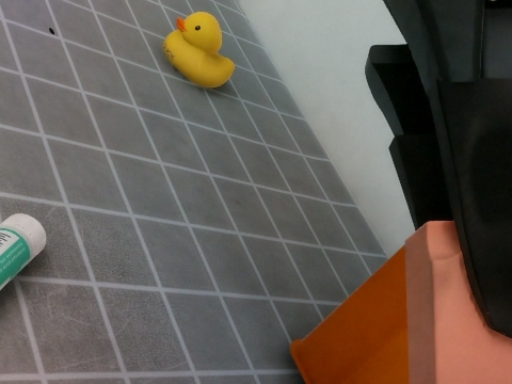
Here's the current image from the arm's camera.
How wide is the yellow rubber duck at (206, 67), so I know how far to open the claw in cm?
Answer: 3.8 cm.
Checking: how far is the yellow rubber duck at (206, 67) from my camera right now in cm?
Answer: 55.9 cm.
